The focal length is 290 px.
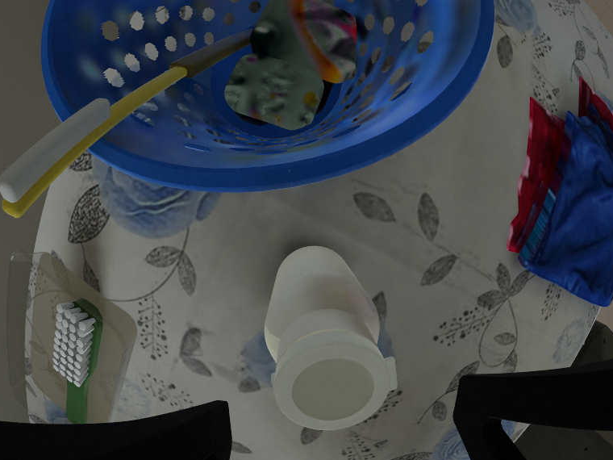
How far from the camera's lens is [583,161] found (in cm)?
15.0

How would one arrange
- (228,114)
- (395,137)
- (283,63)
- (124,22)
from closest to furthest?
(395,137)
(124,22)
(283,63)
(228,114)

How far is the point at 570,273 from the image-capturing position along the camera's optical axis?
16.3 cm

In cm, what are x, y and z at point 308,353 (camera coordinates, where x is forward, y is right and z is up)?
(6.6, 0.1, -3.0)

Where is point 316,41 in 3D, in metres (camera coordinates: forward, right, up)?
(0.117, 0.005, 0.088)

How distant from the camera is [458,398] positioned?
0.202 feet

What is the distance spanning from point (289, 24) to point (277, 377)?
14.4 cm

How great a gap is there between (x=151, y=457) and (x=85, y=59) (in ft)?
0.351

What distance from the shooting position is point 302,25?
116 mm

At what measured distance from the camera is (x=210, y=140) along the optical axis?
0.101m

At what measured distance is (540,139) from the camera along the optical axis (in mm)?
160

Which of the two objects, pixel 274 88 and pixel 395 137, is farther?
pixel 274 88

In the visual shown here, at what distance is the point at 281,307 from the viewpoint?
9.4 cm

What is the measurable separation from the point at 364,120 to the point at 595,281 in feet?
0.844

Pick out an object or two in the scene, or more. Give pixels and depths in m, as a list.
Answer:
- yellow toothbrush (31, 177): 0.035 m
- blue cloth (610, 188): 0.149 m
- small packet (300, 14): 0.115 m
- green scrub brush (87, 335): 0.152 m

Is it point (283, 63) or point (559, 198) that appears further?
point (559, 198)

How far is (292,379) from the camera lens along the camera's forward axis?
6.7cm

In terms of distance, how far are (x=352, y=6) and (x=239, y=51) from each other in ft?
0.238
